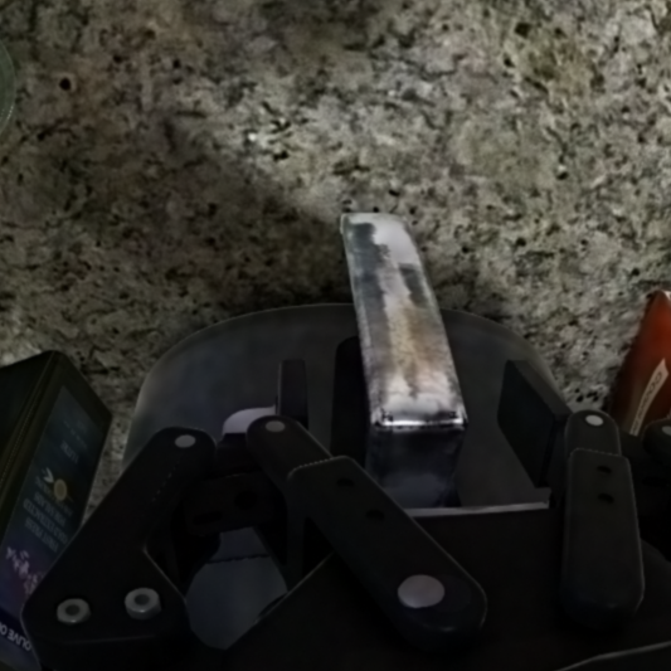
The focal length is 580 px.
### Is it the spot at (465,208) or the spot at (495,548) that's closer to the camera?
The spot at (495,548).

### What's the distance from my viewpoint to the spot at (190,173)?
~276mm.

### From where this photo was taken, how far away is the spot at (661,223)?
~304mm.

### What's the depth to the spot at (389,330)?
~184mm.

